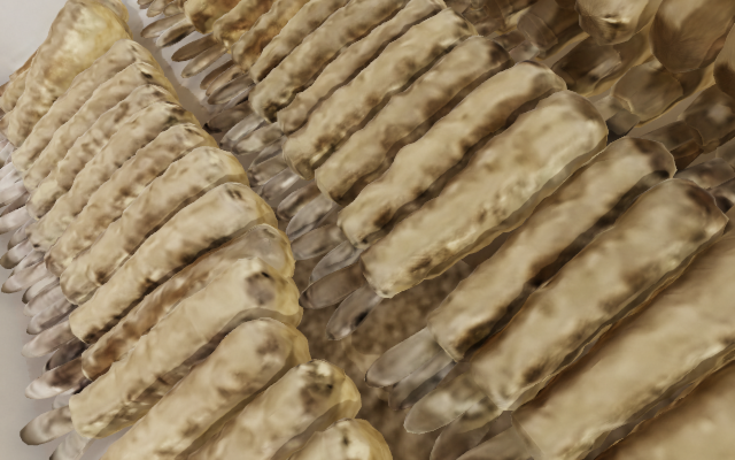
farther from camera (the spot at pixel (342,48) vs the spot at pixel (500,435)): the spot at pixel (342,48)
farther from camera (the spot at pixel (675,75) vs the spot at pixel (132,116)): the spot at pixel (132,116)
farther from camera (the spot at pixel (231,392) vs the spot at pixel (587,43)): the spot at pixel (587,43)
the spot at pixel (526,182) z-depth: 4 inches
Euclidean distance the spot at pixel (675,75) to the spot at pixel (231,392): 5 inches
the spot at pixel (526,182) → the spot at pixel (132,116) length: 5 inches
